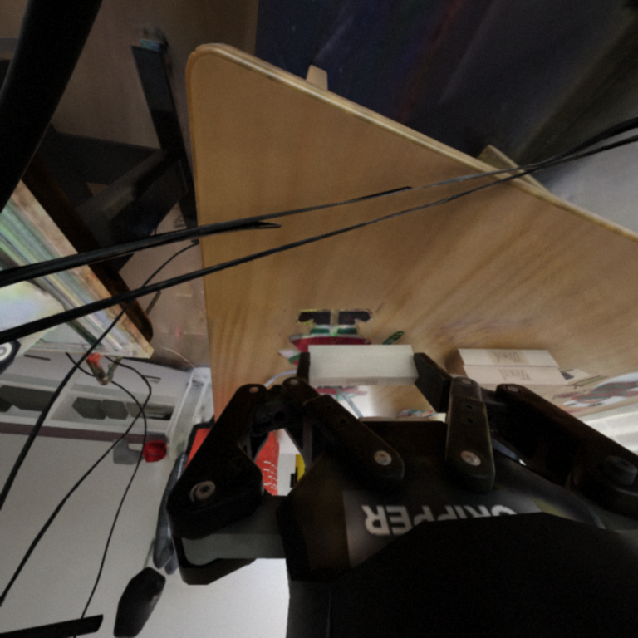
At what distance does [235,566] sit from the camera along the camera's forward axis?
64 millimetres

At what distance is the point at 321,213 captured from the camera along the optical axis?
0.099m

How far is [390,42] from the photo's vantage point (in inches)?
15.93

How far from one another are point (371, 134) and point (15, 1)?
1238 mm

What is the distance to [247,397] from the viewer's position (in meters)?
0.101

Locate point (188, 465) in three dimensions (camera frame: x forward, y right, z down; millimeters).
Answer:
(68, -38, 43)

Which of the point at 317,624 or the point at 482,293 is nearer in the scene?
the point at 317,624

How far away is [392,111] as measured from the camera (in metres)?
0.475

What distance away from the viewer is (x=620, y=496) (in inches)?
2.43

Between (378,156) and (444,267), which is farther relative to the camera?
(444,267)

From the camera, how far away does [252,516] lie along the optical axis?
62 millimetres

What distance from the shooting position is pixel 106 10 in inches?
24.14

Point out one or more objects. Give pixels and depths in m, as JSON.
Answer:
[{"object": "wooden block", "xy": [399, 362], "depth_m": 0.157}]

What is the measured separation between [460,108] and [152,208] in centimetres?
82.6

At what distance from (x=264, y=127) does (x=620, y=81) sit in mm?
1056

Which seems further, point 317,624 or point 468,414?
point 468,414

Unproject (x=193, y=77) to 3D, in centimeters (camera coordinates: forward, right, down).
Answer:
(6.7, -3.7, -7.1)

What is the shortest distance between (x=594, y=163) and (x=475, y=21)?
0.512 metres
